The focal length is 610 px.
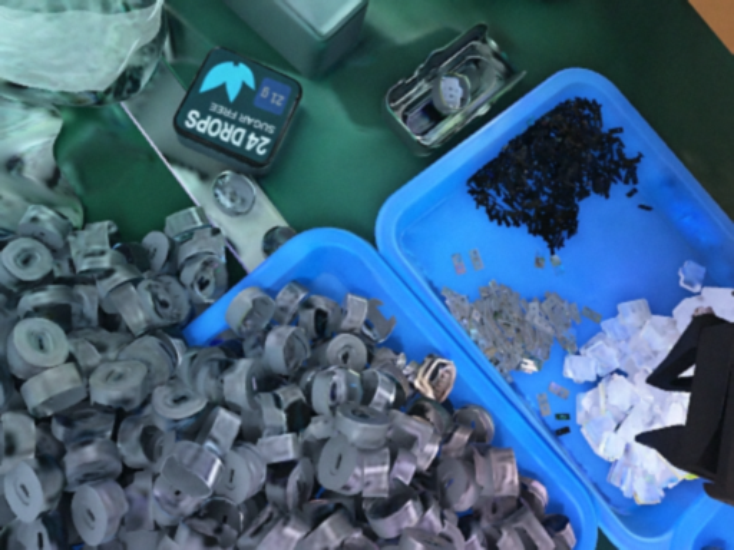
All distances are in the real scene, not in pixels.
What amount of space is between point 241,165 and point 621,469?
1.055 ft

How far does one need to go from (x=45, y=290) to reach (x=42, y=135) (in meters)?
0.13

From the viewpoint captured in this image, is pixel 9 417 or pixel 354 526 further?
pixel 354 526

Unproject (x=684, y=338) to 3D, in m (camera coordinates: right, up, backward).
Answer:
(0.167, -0.034, -0.318)

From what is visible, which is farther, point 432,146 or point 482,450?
point 432,146

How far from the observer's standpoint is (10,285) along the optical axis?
1.089ft

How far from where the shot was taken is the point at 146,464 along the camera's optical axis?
0.31 meters

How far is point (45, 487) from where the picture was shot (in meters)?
0.27

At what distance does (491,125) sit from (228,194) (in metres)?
0.18

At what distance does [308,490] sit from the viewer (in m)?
0.32

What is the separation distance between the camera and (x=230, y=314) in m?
0.34

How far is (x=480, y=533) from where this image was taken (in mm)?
328

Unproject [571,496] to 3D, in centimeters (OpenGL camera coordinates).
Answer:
(12.2, -13.3, -36.3)

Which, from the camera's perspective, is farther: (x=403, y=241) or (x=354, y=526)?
(x=403, y=241)

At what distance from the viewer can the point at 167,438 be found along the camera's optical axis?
12.24 inches

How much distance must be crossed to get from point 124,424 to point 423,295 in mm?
185

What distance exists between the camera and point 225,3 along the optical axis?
1.400 feet
